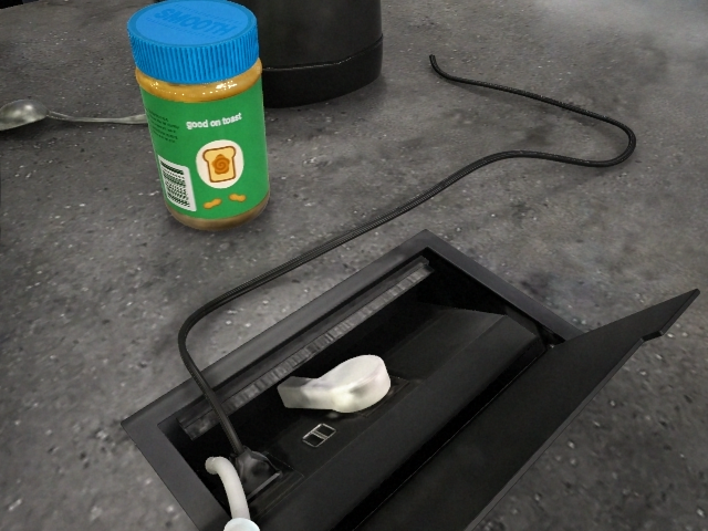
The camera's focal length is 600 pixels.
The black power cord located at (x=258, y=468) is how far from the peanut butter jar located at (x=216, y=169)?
Roughly 18.0 cm

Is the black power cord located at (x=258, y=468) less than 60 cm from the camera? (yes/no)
Yes

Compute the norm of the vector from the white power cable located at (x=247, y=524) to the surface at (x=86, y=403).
Roughly 11.8 cm

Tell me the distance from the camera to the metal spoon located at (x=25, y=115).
Roughly 47.3 cm

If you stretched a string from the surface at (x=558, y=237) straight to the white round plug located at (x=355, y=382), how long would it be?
Roughly 18.9 cm

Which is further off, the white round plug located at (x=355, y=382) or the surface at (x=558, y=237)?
The surface at (x=558, y=237)

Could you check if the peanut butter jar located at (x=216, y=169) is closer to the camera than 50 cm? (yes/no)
Yes

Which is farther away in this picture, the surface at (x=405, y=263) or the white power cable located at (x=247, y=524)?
The surface at (x=405, y=263)

